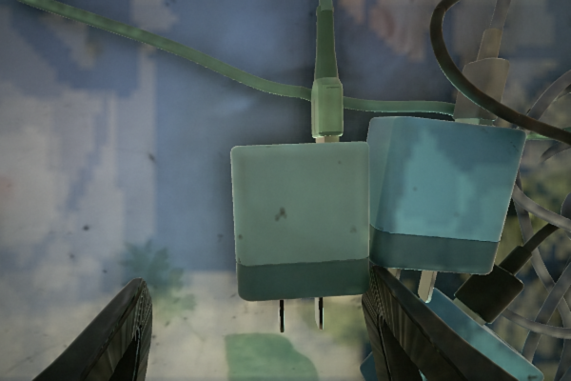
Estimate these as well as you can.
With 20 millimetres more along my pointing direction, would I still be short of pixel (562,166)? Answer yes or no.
yes

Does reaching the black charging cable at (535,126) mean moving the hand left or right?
right

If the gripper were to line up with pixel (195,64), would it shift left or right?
left

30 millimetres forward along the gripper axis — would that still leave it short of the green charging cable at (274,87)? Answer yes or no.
yes

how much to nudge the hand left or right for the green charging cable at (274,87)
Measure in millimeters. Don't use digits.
right: seven millimetres

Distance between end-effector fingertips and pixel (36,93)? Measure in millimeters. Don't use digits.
ninety-five millimetres

